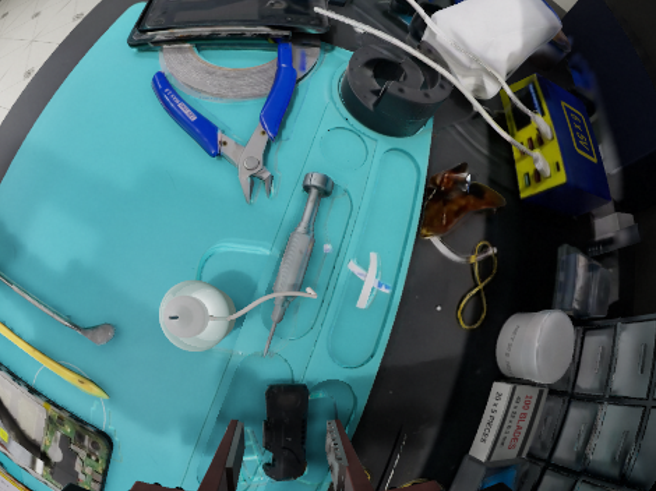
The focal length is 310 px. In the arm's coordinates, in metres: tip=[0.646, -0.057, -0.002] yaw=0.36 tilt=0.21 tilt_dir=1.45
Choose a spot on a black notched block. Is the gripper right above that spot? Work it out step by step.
Black notched block: pixel (279, 419)
Going straight down, the gripper lands at: (282, 426)
Offset right in the picture ≈ -0.002 m
Offset up in the picture ≈ 0.005 m
Picture right, in the arm's axes = (cos(yaw), sin(yaw)) = (cos(0.36), sin(0.36)) = (0.936, 0.352)
Picture up, in the arm's axes = (-sin(yaw), cos(yaw)) = (-0.352, 0.936)
Move = offset right × picture right + offset up × picture up = -0.002 × (0.936, 0.352) + 0.005 × (-0.352, 0.936) = (-0.004, 0.004) m
New position = tip + move = (0.646, -0.057) + (-0.004, 0.004) = (0.642, -0.053) m
Length of the move = √((-0.004)² + 0.004²) = 0.006 m
Lined up (within 0.02 m)? 0.006 < 0.02, so yes
